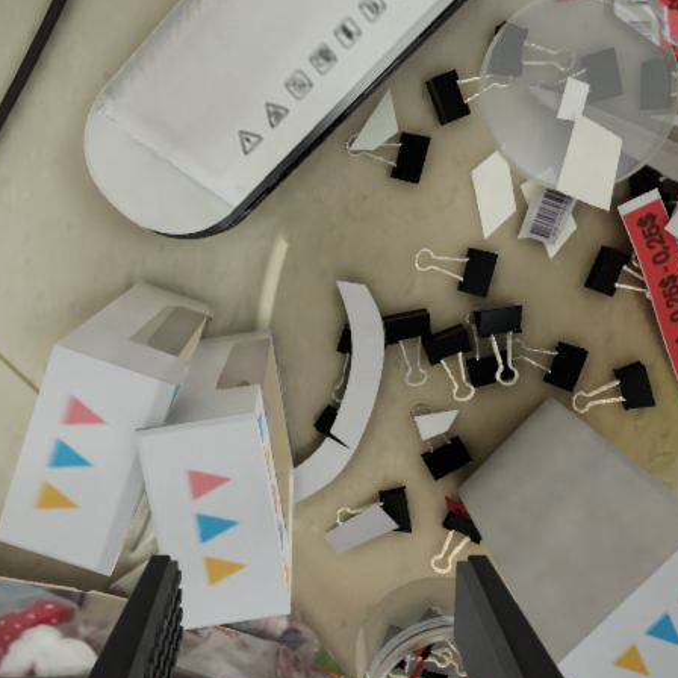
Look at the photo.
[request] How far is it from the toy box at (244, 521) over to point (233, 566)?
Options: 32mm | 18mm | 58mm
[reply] 18mm
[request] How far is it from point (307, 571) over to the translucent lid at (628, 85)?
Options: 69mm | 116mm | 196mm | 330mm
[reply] 330mm
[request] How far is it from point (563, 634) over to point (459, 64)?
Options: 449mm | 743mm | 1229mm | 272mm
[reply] 272mm
